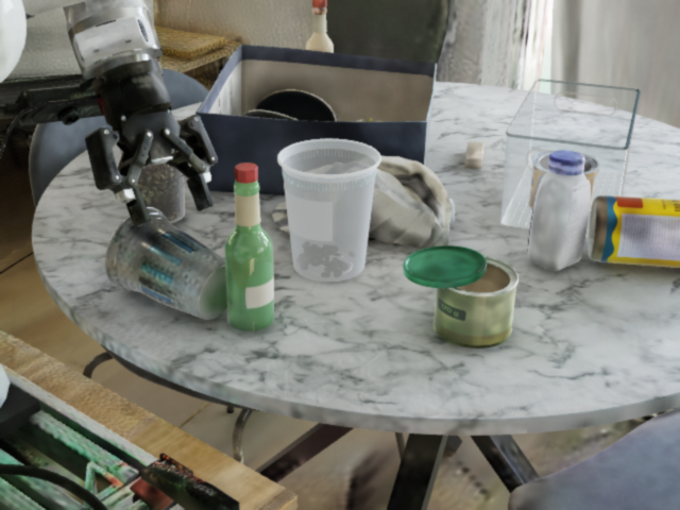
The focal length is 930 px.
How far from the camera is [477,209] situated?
124.5 centimetres

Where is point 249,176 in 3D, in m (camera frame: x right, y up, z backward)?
(-0.088, 0.076, -0.898)

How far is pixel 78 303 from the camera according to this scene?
101.6 centimetres

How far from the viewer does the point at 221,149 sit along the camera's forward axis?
4.103 feet

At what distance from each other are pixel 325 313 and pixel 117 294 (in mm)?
236

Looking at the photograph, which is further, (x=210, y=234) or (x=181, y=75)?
(x=181, y=75)

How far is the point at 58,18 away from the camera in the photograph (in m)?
2.696

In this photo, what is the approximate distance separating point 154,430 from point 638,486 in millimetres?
670

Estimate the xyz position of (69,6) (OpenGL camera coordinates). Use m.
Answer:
(-0.279, 0.256, -0.957)

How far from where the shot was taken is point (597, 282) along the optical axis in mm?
1070

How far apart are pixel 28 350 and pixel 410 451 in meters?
0.624

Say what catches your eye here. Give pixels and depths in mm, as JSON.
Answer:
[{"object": "large translucent plastic container", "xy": [341, 190], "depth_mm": 999}, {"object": "green can", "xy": [474, 309], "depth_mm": 923}, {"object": "sauce bottle", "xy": [320, 15], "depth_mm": 1592}, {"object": "gray cup", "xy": [171, 258], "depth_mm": 966}, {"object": "green bottle", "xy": [242, 286], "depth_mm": 940}, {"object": "white bottle", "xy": [560, 234], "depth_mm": 1060}]

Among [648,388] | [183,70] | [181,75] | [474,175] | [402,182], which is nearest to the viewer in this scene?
[648,388]

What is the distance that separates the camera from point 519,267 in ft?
3.610

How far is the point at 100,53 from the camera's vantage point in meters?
0.917

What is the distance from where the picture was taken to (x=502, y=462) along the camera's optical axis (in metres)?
1.483

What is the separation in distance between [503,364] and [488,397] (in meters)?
0.059

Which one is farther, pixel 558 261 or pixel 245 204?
pixel 558 261
